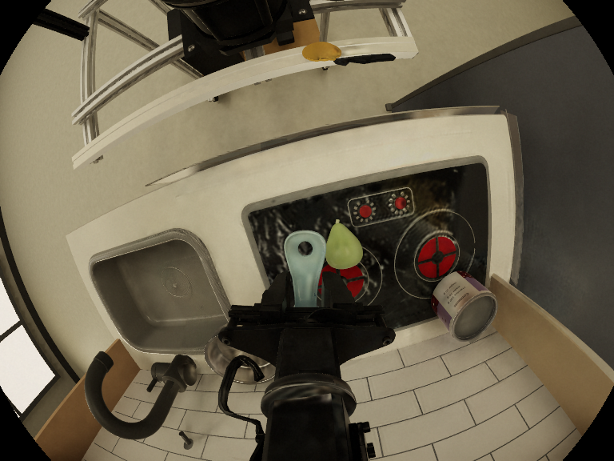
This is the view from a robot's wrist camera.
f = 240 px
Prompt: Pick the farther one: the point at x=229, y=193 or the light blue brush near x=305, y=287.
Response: point at x=229, y=193

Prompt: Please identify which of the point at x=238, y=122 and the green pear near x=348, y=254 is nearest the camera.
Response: green pear near x=348, y=254

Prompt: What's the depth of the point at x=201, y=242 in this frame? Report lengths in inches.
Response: 9.4

